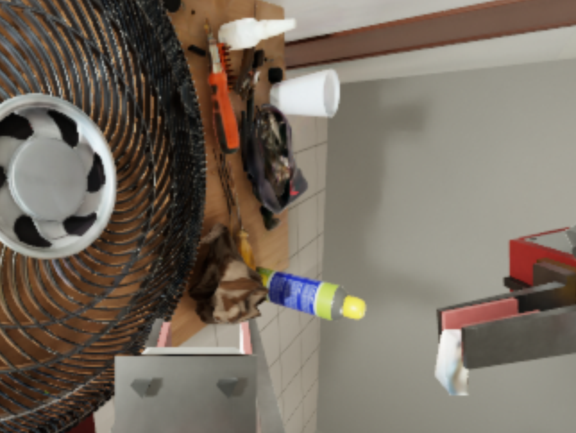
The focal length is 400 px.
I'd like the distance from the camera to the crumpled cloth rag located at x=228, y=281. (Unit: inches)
22.8 inches

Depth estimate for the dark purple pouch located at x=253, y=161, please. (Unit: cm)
71.8 centimetres

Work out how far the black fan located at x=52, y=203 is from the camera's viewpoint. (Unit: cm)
28.4 centimetres

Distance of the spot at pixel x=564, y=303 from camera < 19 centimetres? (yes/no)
no

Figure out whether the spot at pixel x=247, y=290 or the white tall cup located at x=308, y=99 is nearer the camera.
the spot at pixel x=247, y=290

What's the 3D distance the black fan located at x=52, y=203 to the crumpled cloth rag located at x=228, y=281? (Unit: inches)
12.9 inches

